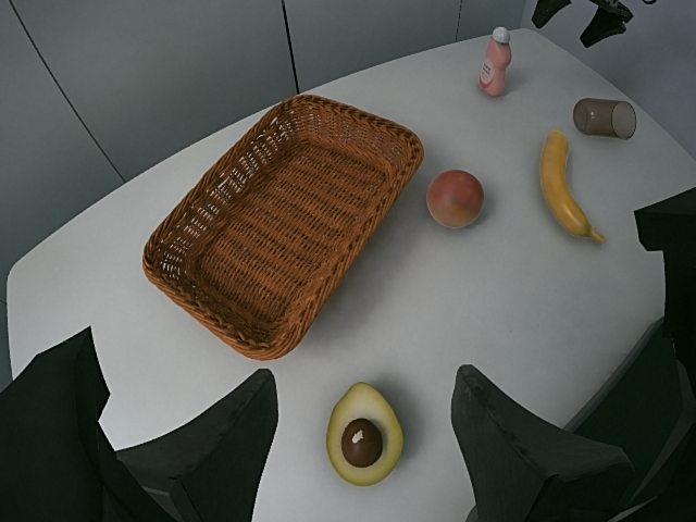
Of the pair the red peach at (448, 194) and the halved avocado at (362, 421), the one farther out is the red peach.
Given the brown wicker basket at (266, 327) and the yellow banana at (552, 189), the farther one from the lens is the yellow banana.
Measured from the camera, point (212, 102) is 23.1 inches away.
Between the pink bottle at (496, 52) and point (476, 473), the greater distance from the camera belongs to the pink bottle at (496, 52).
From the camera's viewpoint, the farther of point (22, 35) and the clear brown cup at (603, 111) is the clear brown cup at (603, 111).
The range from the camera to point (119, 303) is 14.7 inches.
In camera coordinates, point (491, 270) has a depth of 14.7 inches.
